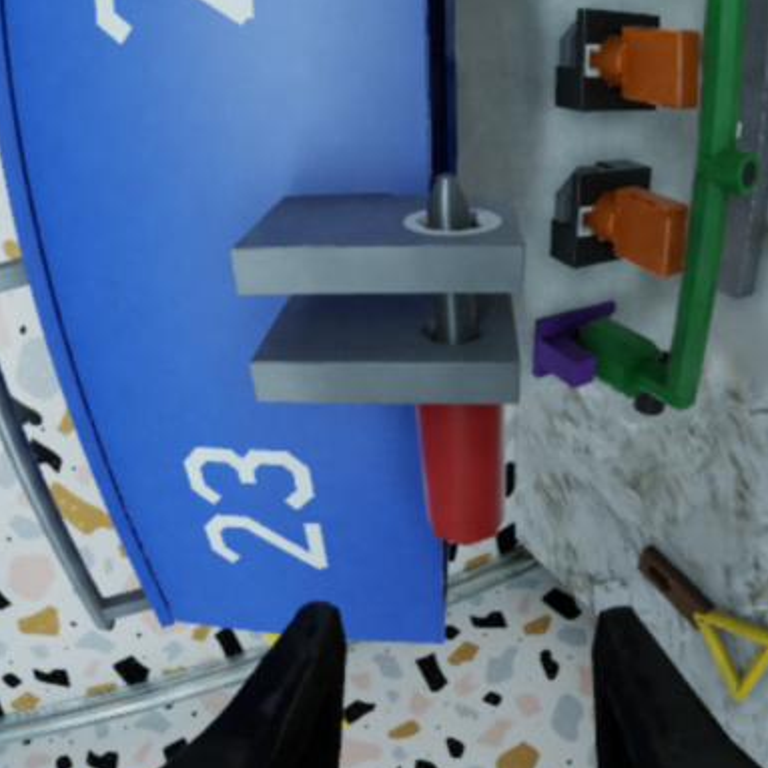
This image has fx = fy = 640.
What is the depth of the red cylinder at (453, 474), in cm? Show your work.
Physical size ≈ 1.7 cm
Edge pixels: (421, 474), (505, 474)
Size in the image = 505 - 421 = 84 px
Depth = focal length · physical size / size in the image = 640 · 1.7 / 84 = 13.0 cm
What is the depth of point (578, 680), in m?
0.646
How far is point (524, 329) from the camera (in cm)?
29.6
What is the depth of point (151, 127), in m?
0.114
